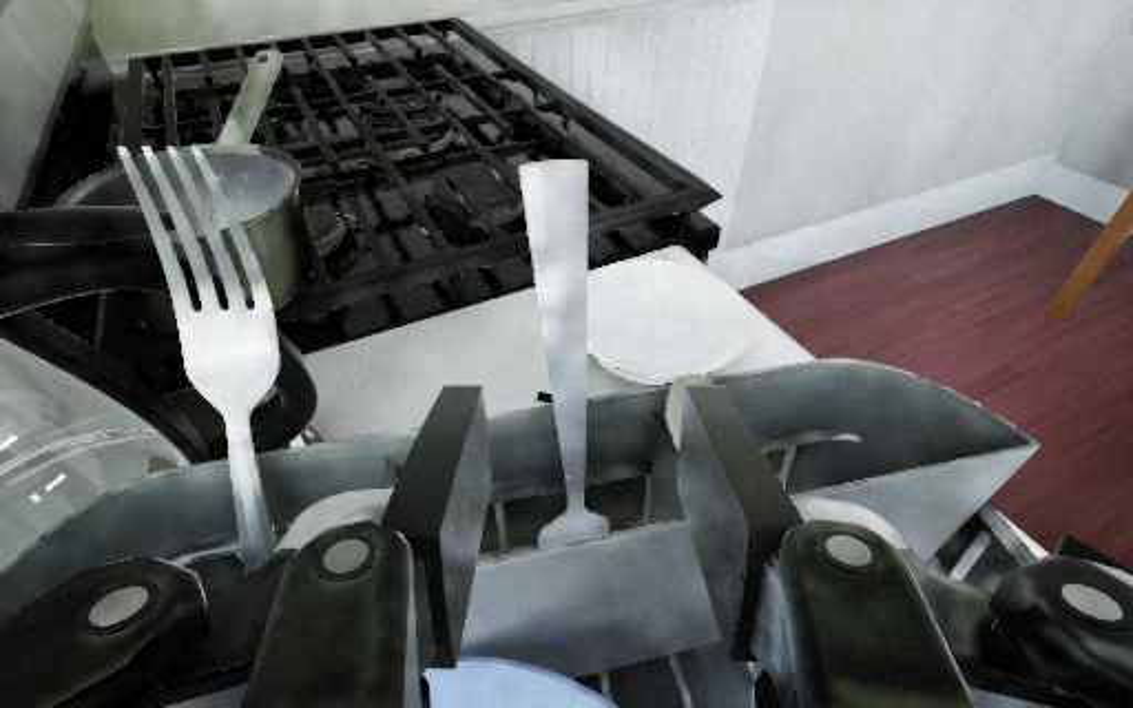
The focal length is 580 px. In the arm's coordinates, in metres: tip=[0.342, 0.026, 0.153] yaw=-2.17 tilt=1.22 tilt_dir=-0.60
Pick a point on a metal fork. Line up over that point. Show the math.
Metal fork: at (211, 344)
Going straight down, the gripper lands: below the picture
Error right in the picture ≈ -0.107 m
Error up in the picture ≈ 0.059 m
Picture right, in the arm's axes = (cos(yaw), sin(yaw)) = (cos(-2.17), sin(-2.17)) = (-0.564, -0.826)
Picture up, in the arm's axes = (-sin(yaw), cos(yaw)) = (0.826, -0.564)
Move = error right × picture right + error up × picture up = -0.107 × (-0.564, -0.826) + 0.059 × (0.826, -0.564) = (0.109, 0.055) m
Target = tip + move = (0.342, 0.026) + (0.109, 0.055) = (0.451, 0.081) m
Length of the move = √(0.109² + 0.055²) = 0.122 m
Lined up before the move (within 0.02 m)? 0.122 ≥ 0.02, so no
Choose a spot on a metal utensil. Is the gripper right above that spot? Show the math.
Metal utensil: at (549, 228)
Going straight down, the gripper lands: below the picture
Error right in the picture ≈ -0.008 m
Error up in the picture ≈ 0.079 m
Picture right, in the arm's axes = (cos(yaw), sin(yaw)) = (cos(-2.17), sin(-2.17)) = (-0.564, -0.826)
Picture up, in the arm's axes = (-sin(yaw), cos(yaw)) = (0.826, -0.564)
Move = error right × picture right + error up × picture up = -0.008 × (-0.564, -0.826) + 0.079 × (0.826, -0.564) = (0.070, -0.038) m
Target = tip + move = (0.342, 0.026) + (0.070, -0.038) = (0.412, -0.012) m
Length of the move = √(0.070² + (-0.038)²) = 0.080 m
Lined up (within 0.02 m)? 0.080 ≥ 0.02, so no
